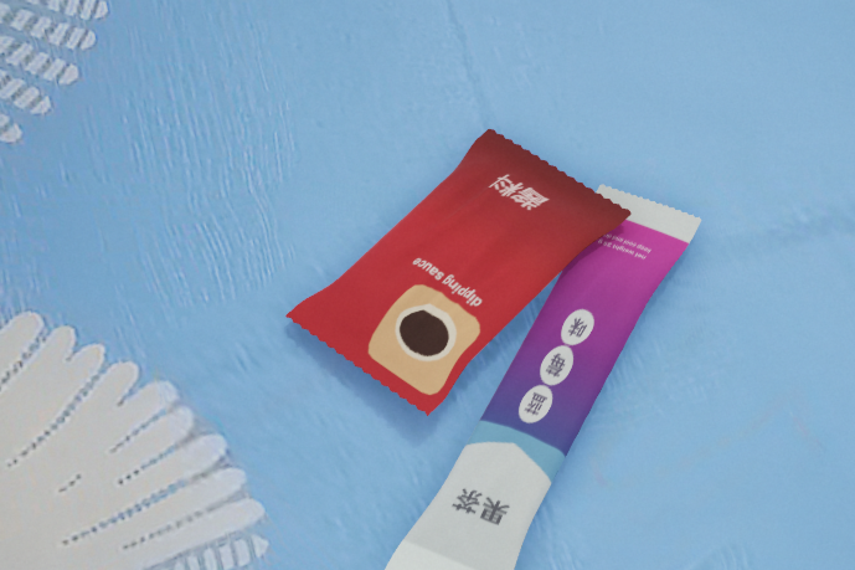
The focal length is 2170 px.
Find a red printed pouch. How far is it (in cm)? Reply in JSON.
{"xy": [398, 291], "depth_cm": 70.5}
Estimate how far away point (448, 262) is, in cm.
71.0
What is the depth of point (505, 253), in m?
0.711
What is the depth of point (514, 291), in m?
0.701
